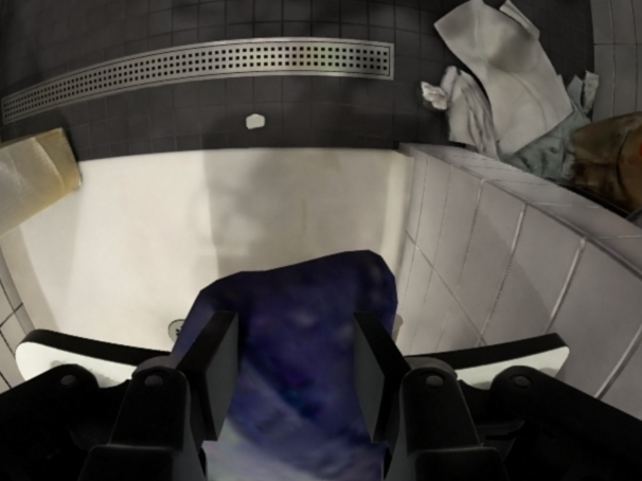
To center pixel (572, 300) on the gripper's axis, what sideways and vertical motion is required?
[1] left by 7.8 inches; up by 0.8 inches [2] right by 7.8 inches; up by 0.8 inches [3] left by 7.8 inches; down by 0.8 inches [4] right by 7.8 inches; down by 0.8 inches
4

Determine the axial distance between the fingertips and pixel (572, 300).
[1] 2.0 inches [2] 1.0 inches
1

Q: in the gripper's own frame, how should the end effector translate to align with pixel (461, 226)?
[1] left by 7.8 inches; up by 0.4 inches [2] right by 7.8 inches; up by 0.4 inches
2

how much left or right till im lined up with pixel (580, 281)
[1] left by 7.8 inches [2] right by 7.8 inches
2

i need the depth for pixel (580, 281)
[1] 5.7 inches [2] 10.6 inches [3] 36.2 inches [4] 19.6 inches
1

